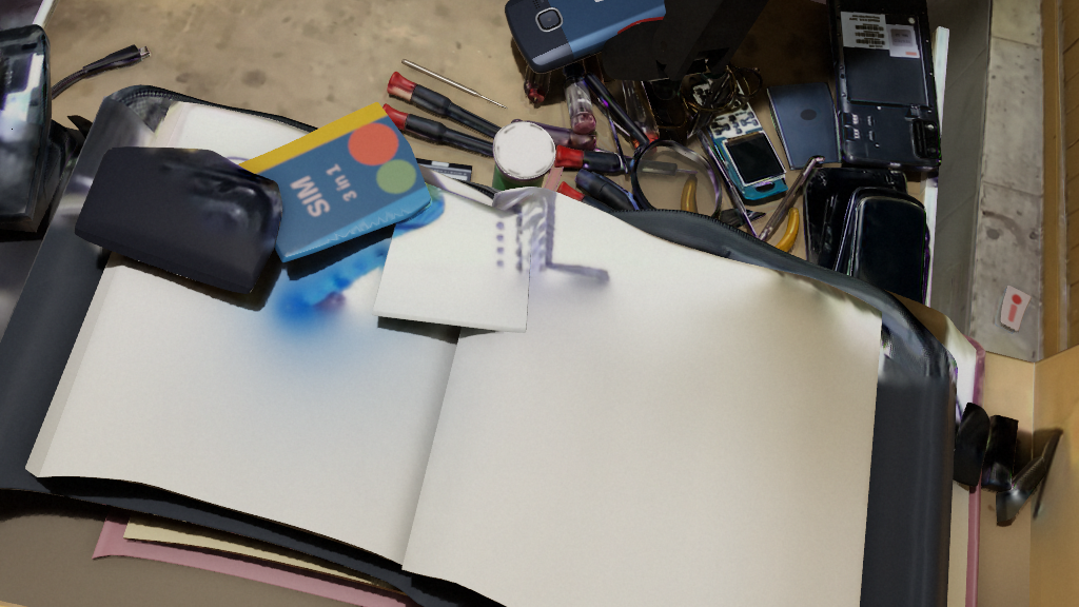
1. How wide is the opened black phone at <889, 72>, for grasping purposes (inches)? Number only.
2.3
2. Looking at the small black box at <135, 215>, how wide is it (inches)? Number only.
2.1
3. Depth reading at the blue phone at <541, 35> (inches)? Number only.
24.1
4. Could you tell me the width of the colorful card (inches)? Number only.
2.4
